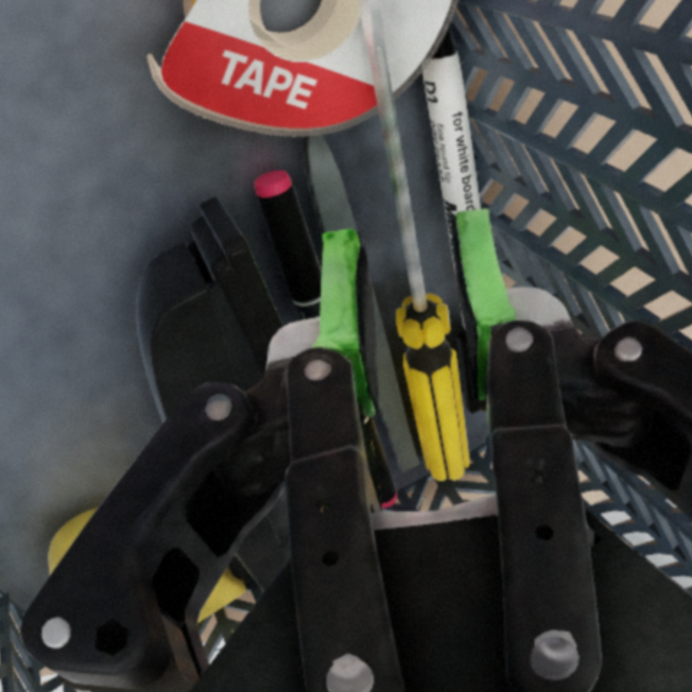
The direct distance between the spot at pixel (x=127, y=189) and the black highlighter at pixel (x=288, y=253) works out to 2 inches.
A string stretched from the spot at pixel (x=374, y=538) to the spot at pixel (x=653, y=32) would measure 4 inches.
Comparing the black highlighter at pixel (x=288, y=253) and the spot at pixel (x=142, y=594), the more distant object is the black highlighter at pixel (x=288, y=253).
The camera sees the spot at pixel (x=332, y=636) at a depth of 3 inches.
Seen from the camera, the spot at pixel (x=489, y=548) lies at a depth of 4 inches.
